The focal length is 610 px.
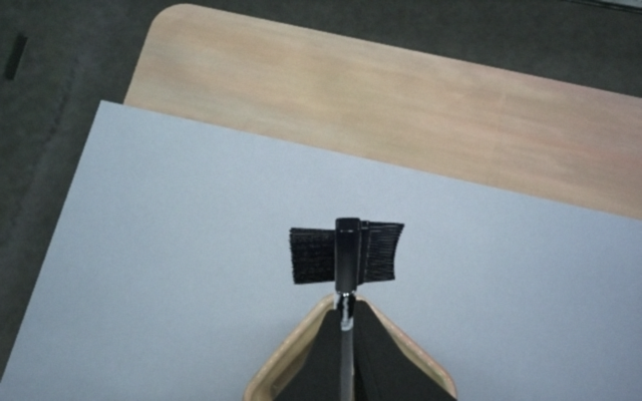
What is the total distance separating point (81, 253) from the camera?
406mm

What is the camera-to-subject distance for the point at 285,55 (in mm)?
466

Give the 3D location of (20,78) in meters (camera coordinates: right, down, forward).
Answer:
(-0.583, -0.237, 1.181)

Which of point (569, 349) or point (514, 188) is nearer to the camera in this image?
point (569, 349)

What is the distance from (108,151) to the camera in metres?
0.424

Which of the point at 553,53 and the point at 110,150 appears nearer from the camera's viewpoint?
the point at 110,150

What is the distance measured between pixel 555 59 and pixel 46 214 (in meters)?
1.013

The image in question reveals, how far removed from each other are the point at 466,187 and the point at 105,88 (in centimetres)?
94.0

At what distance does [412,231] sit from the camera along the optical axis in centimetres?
41.1

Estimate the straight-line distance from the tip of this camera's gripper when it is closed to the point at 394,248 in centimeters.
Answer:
3.5

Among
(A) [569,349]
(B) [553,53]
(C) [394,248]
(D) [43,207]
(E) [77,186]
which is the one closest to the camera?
(C) [394,248]

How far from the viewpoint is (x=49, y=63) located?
3.903ft

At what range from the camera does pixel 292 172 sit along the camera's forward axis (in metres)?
0.421

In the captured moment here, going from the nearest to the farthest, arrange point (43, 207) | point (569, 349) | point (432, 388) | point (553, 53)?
point (432, 388) → point (569, 349) → point (43, 207) → point (553, 53)

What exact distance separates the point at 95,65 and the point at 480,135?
0.951m

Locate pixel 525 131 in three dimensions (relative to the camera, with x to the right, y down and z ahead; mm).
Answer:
(151, -51, 451)

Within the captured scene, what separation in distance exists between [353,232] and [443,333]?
291mm

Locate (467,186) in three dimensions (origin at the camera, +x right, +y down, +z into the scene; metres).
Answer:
(0.101, -0.009, 0.419)

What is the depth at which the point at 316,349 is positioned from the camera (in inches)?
5.09

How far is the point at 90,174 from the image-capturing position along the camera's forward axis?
420 millimetres

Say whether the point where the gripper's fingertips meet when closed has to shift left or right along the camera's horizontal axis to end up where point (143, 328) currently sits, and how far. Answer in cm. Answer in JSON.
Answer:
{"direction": "left", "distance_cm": 12.1}

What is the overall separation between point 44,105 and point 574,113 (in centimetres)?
101.9

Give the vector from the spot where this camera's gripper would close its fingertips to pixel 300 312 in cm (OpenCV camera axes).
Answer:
(-2.0, 4.1, 23.9)

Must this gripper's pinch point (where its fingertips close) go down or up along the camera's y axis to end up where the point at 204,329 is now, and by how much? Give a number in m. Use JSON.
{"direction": "down", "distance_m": 0.052}

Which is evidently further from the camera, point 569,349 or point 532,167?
point 532,167

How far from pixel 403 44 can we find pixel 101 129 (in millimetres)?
878

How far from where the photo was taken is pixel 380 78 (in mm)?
461
